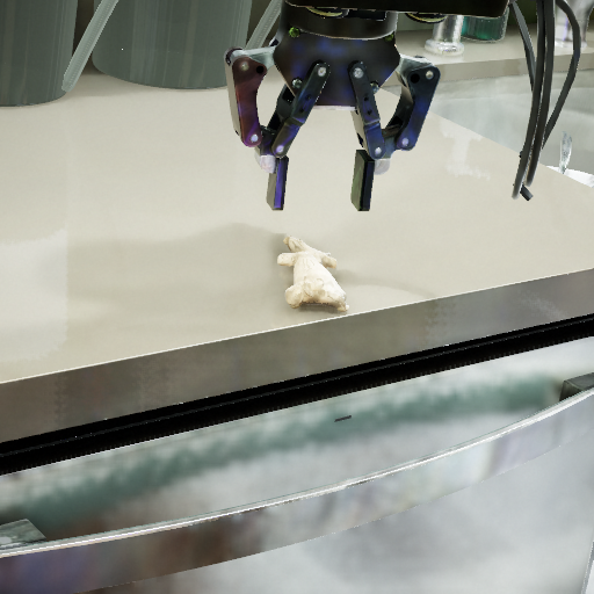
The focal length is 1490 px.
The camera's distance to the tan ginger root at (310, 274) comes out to 97.5 centimetres.
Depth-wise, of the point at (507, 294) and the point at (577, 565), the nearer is the point at (507, 294).
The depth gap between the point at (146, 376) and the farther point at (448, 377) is 17.1 centimetres.
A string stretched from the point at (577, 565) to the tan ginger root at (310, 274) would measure 43.1 centimetres.
